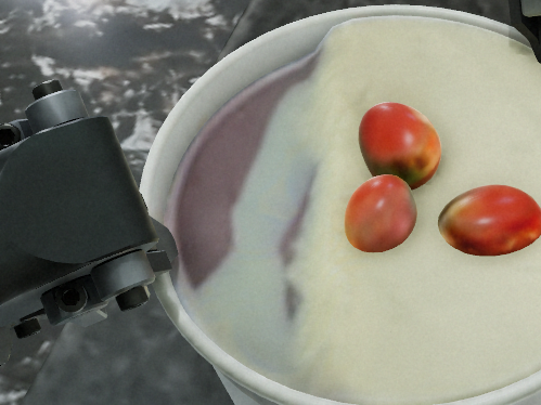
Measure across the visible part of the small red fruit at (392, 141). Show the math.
True size ≈ 2.4 cm
Edge pixels: (358, 130), (441, 158)
Size in the image = sqrt((441 - 358)^2 + (158 - 130)^2) = 88 px
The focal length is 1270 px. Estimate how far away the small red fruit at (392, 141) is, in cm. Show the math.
Depth = focal length * true size / size in the image = 1270 * 2.4 / 88 = 34.6 cm
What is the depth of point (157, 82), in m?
1.722
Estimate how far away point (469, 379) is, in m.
0.299
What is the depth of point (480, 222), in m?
0.319
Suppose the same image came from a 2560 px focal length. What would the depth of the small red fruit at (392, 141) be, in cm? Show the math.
Depth = focal length * true size / size in the image = 2560 * 2.4 / 88 = 69.8 cm
